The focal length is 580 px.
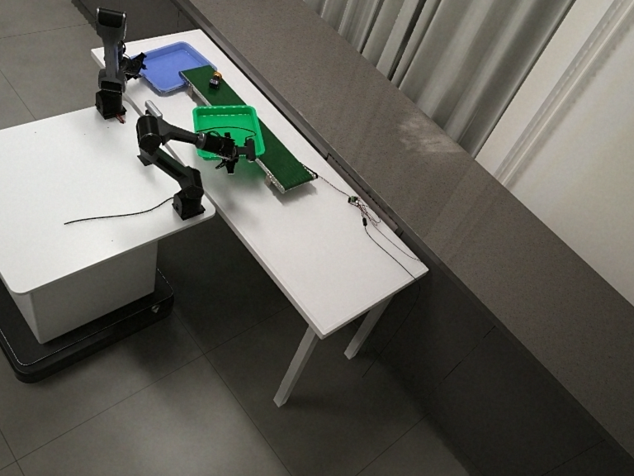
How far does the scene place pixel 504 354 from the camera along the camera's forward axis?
6.881ft

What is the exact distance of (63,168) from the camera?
207.6cm

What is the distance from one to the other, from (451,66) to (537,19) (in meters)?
0.44

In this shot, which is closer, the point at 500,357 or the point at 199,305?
the point at 500,357

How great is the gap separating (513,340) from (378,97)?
126.9 centimetres

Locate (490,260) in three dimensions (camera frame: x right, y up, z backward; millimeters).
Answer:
(664, -87, -2202)

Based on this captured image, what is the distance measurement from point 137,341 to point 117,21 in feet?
4.32

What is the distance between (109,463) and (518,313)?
1.62 metres

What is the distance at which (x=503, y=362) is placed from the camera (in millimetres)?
2116

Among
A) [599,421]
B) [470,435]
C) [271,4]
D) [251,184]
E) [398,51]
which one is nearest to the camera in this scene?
[599,421]

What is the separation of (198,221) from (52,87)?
1876 millimetres

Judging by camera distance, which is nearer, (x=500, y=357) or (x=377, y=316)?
(x=500, y=357)

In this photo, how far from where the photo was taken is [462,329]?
7.271 ft

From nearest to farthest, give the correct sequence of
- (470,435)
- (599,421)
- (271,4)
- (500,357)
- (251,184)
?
(599,421)
(500,357)
(251,184)
(470,435)
(271,4)

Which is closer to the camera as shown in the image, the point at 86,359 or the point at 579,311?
the point at 579,311

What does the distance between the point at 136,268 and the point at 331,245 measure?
31.00 inches

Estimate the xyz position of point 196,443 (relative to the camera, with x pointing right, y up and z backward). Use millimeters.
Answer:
(-483, -821, -2328)

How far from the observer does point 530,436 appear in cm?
215.4

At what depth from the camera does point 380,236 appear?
7.405 ft

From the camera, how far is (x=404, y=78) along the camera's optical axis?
2.76 meters

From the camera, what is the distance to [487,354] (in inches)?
85.28

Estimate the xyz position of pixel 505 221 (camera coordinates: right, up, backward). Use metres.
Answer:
(0.776, 0.069, -2.369)

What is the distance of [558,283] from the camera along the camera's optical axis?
2.22m
